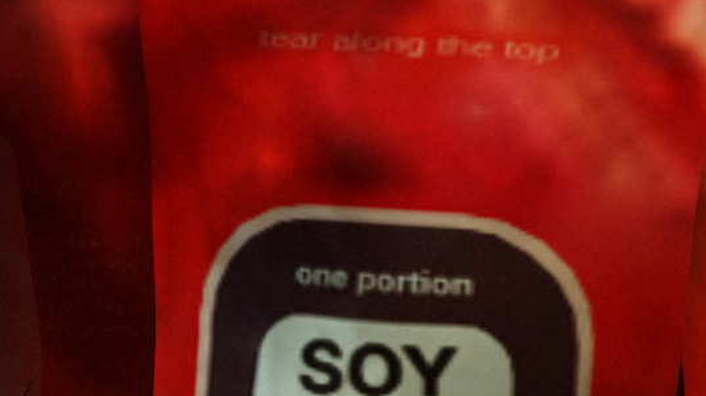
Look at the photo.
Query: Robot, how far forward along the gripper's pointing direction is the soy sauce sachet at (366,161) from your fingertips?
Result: 6 millimeters
